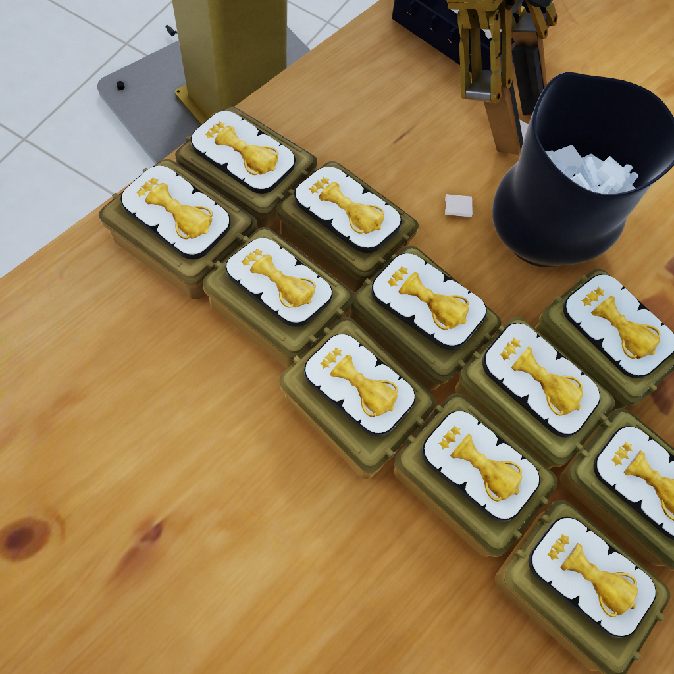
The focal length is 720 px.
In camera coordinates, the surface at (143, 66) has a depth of 1.561 metres.
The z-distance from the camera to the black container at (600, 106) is 0.527 metres.
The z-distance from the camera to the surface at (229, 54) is 1.282 metres.
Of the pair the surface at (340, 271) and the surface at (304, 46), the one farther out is the surface at (304, 46).
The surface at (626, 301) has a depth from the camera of 0.536 metres.
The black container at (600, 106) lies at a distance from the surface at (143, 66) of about 1.274 metres.
